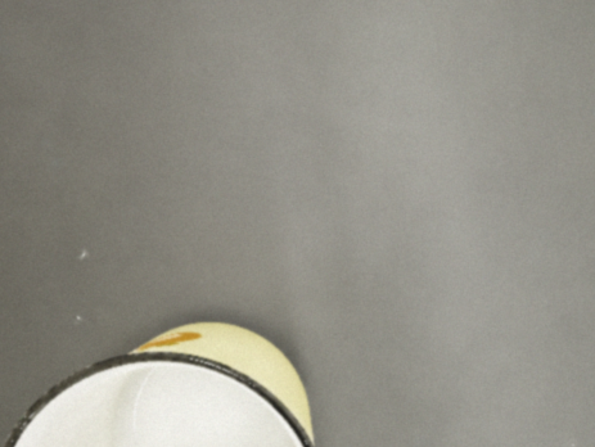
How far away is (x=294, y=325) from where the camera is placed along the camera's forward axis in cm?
23.2

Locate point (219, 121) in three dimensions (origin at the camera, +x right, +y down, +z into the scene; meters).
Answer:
(-0.034, -0.044, 0.234)

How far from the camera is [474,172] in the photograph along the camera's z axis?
232 millimetres

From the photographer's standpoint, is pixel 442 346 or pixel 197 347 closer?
pixel 197 347

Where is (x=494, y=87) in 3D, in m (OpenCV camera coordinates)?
(0.086, -0.059, 0.232)

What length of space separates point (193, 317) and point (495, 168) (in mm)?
148

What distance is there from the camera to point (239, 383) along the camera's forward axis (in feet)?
0.480

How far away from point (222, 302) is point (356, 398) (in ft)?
0.239

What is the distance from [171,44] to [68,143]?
62 mm

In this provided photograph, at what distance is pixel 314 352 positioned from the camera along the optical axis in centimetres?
23.1

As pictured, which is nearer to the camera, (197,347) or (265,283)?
(197,347)

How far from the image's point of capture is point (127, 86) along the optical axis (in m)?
0.235

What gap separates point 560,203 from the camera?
0.757 ft

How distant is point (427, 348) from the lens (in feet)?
0.756

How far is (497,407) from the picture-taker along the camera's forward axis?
230mm

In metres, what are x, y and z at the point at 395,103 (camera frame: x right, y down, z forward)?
(0.043, -0.052, 0.233)

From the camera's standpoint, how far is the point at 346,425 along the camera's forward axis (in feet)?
0.756

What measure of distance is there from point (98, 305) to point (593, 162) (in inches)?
8.92

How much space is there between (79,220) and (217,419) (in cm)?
10.5

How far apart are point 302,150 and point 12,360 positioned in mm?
157

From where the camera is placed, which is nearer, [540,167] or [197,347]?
[197,347]
